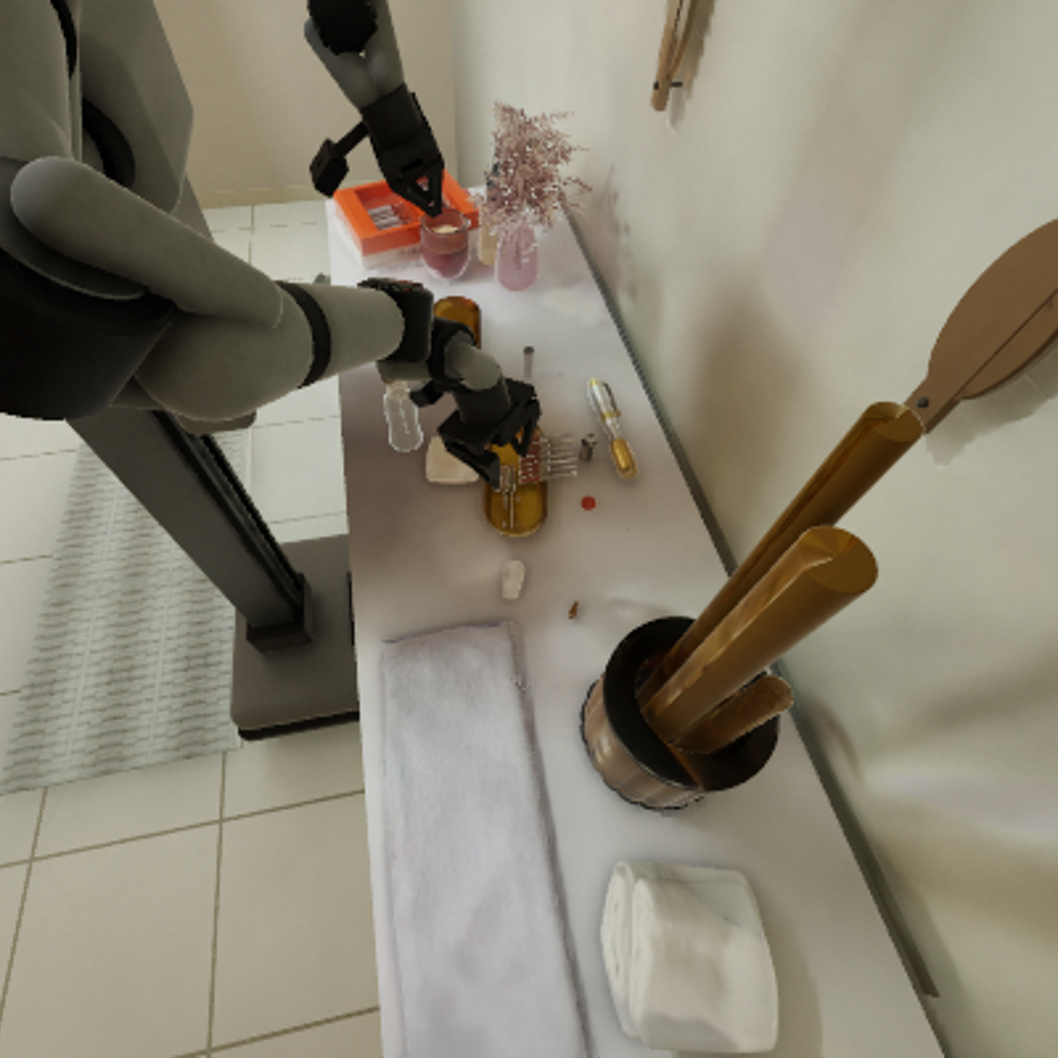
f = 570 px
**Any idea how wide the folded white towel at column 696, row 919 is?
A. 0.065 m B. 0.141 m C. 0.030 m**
B

